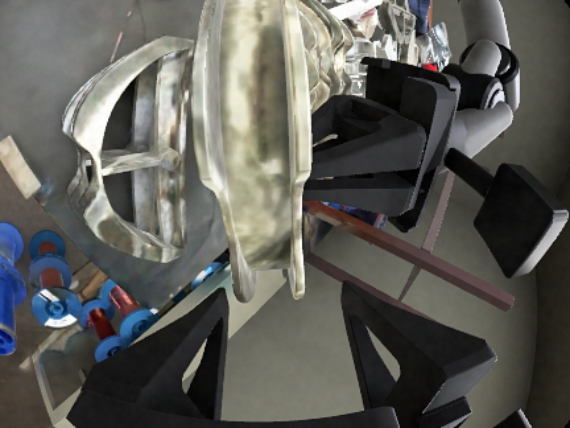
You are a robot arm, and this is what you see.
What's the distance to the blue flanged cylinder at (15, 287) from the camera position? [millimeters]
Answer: Somewhere near 414 mm.
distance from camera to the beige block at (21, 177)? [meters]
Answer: Around 0.107 m.
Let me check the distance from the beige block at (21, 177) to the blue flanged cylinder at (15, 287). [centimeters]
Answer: That's roughly 79.0 cm.
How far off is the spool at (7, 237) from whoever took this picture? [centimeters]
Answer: It's roughly 51.8 cm from the lens.
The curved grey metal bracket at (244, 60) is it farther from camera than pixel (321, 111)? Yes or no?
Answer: no
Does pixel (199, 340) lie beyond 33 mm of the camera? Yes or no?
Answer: yes
